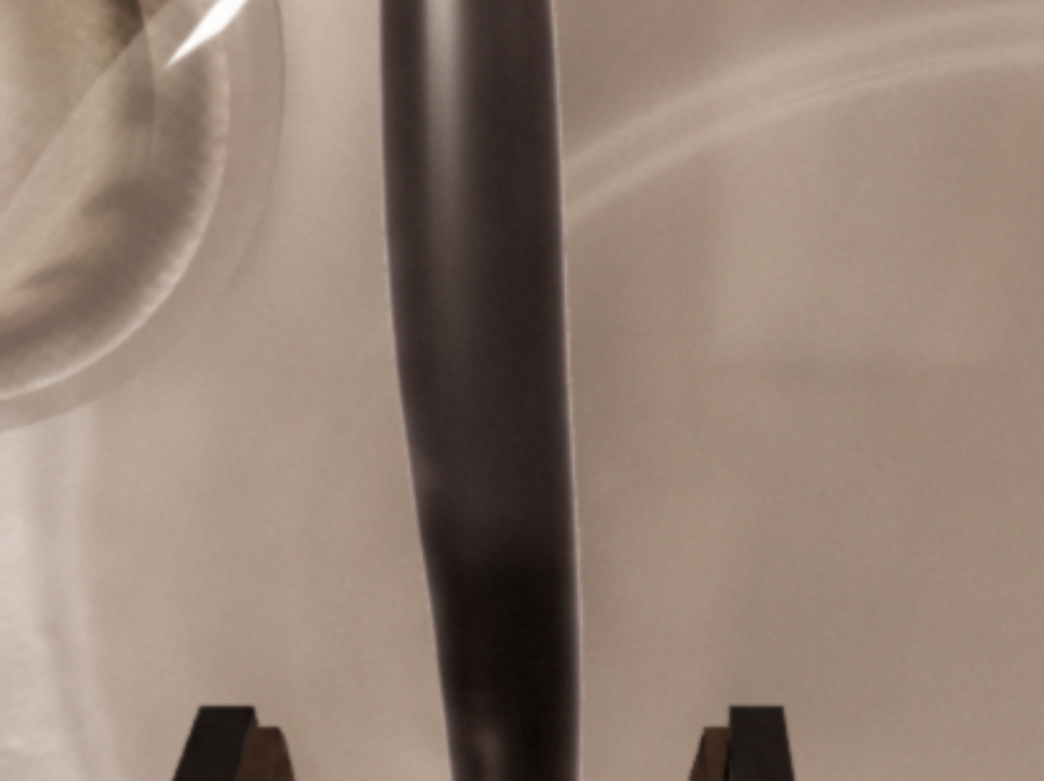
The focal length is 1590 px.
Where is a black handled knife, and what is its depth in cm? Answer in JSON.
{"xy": [485, 106], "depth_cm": 11.2}
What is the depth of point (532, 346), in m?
0.12
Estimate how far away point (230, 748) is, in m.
0.12
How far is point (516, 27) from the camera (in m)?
0.11
